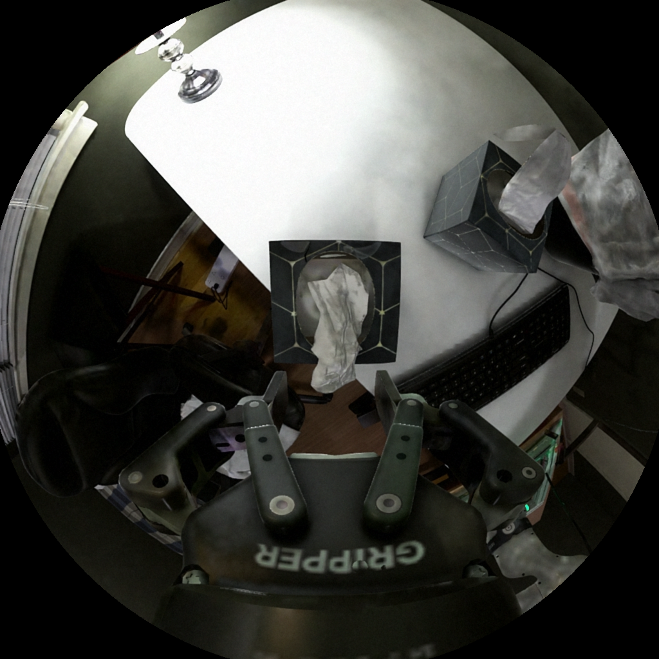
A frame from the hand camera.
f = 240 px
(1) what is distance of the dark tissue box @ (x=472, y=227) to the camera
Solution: 18.7 centimetres.
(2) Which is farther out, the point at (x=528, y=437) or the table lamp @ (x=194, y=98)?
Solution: The point at (x=528, y=437).
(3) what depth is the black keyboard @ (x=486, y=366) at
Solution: 32.9 centimetres.
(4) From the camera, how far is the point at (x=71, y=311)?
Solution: 43.0 centimetres.
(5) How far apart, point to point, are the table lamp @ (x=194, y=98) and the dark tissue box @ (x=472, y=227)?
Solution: 48.8 centimetres.
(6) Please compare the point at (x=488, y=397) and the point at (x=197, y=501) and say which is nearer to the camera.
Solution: The point at (x=488, y=397).
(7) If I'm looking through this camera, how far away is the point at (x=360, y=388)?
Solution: 118.4 centimetres.
